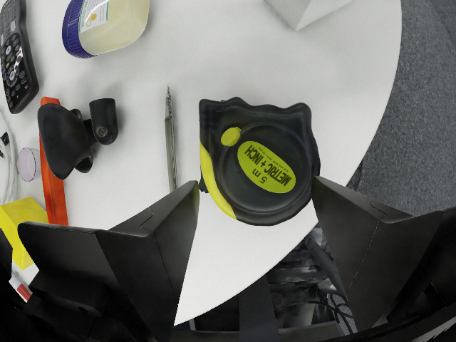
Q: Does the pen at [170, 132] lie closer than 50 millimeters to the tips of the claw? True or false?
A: false
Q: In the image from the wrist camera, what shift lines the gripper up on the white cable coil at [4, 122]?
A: left 285 millimeters and up 34 millimeters
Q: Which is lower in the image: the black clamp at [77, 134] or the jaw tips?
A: the jaw tips
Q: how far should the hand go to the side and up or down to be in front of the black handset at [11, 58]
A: left 252 millimeters and up 105 millimeters
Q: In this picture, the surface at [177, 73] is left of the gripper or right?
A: left
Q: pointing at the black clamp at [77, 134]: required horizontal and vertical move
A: left 130 millimeters and up 18 millimeters
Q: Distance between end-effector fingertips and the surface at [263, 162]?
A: roughly 17 millimeters
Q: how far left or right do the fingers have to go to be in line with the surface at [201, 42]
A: left 37 millimeters
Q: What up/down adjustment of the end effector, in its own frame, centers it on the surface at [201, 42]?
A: up 80 millimeters
